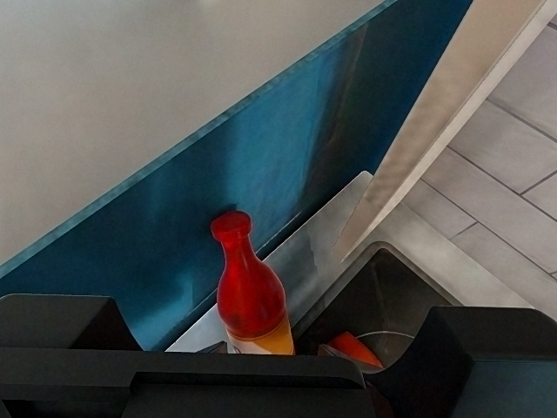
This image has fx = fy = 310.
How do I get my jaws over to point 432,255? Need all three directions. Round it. 5 in to the right, 0 in up and 3 in forward to reach point 432,255.
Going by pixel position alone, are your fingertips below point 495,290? Yes.
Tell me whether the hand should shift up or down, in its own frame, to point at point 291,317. In the tool frame, pointing straight at point 291,317 requires the gripper to move down.
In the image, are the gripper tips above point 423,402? Yes.
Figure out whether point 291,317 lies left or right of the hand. Right, no doubt.
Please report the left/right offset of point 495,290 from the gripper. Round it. Around 6 in to the right.
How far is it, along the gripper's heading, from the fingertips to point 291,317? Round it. Roughly 2 in.
